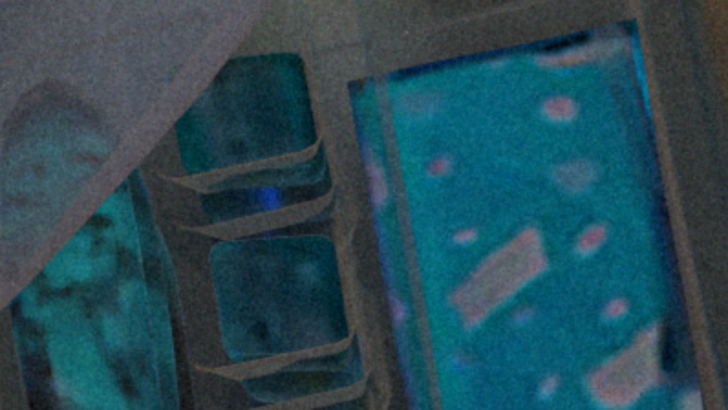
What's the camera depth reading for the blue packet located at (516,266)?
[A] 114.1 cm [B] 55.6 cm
B
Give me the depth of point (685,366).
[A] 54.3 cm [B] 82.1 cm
A
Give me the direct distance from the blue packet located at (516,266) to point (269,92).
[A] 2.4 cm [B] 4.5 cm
B
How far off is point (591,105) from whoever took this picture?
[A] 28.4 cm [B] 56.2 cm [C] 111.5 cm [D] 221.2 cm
B
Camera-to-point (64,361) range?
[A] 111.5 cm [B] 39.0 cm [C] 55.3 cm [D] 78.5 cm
C
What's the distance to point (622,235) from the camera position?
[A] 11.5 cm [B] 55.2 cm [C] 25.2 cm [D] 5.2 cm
B
